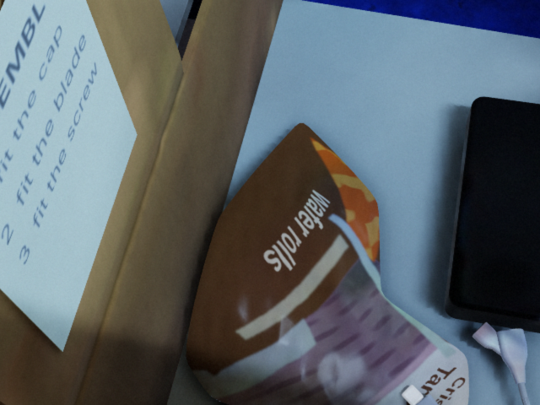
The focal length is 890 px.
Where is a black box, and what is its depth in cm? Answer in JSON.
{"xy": [496, 284], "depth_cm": 52.2}
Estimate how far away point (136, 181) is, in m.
0.401
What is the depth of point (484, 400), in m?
0.529
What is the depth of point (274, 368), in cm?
52.4
